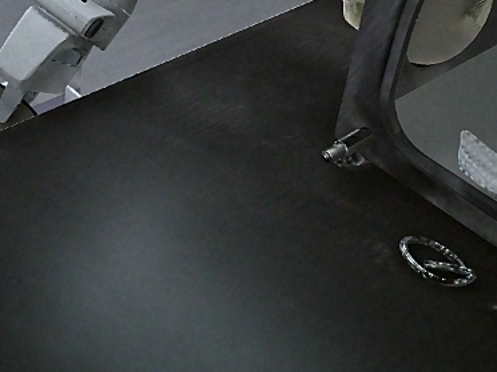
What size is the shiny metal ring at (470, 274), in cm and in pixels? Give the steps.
Actual size ≈ 6.4 cm
Edges: (401, 240), (467, 283)
Apparent size = sqrt((467 - 401)^2 + (283 - 240)^2) = 79 px
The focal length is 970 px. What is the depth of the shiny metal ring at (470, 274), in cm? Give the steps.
Distance = focal length * actual size / apparent size = 970 * 6.4 / 79 = 78.6 cm
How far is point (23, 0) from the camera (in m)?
2.60
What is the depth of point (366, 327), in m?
0.76
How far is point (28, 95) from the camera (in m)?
1.02
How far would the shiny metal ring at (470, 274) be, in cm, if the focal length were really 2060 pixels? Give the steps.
Distance = focal length * actual size / apparent size = 2060 * 6.4 / 79 = 166.9 cm
